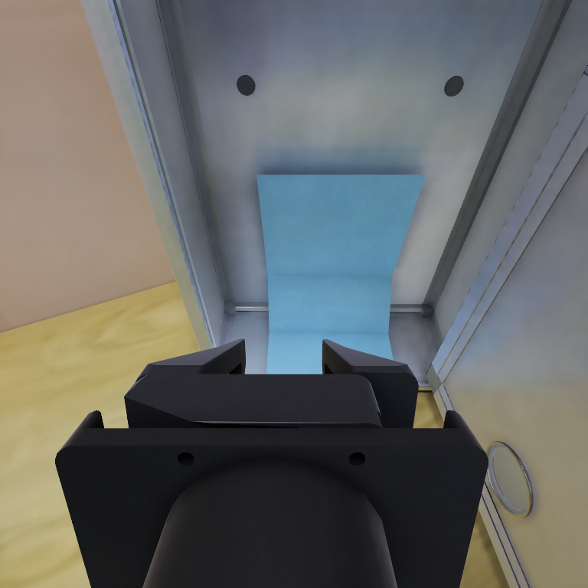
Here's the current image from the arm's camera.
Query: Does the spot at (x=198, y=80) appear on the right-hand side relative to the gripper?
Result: nope
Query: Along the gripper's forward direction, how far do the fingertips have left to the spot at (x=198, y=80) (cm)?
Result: 6.4 cm.
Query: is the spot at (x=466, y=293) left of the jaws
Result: nope
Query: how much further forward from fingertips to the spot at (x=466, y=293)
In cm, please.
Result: 8.8 cm more.
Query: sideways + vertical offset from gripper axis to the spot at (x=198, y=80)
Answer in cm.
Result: Shift 4.7 cm to the left and 13.1 cm up.
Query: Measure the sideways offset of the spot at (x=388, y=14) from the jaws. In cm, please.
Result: I'd say 5.1 cm to the right.
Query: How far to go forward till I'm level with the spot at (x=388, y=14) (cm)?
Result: About 4.9 cm, forward only.
